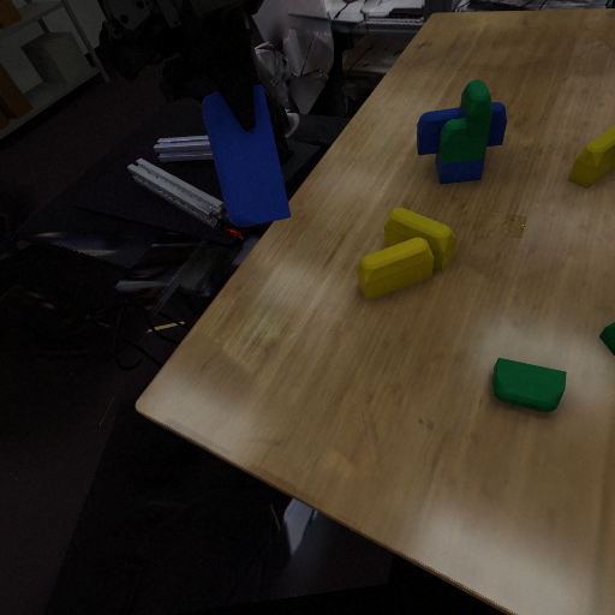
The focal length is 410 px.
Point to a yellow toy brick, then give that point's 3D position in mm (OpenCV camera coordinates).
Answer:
(591, 172), at (409, -194, 589)

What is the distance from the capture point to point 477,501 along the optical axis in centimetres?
39.1

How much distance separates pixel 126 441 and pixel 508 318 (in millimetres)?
1260

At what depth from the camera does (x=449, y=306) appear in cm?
52.8

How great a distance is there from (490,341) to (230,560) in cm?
95.5

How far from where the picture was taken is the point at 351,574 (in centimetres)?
100.8

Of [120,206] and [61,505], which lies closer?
[120,206]

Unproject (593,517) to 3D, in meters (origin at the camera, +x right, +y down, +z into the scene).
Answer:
(0.256, 0.188, 0.366)

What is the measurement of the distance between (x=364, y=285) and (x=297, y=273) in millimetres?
119

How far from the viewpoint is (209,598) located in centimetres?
103.2

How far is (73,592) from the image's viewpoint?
1.098 meters

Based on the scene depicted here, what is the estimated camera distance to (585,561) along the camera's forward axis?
0.349m

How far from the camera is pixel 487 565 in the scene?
360mm

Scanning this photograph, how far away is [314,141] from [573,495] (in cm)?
73.2

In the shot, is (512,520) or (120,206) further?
(120,206)

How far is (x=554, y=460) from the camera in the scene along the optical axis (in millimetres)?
399

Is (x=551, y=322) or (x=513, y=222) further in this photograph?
(x=513, y=222)

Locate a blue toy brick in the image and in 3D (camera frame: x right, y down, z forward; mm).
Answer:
[258, 195], at (-49, -112, 409)

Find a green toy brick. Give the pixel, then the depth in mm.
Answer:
(507, 376), 426 mm

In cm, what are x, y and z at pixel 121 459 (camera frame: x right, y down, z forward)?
(-59.2, 48.5, 130.5)
